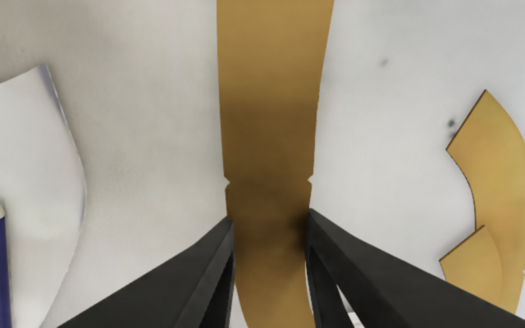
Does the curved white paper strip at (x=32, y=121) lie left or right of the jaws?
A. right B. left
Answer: B. left
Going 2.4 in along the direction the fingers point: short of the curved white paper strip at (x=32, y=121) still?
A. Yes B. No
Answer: B. No
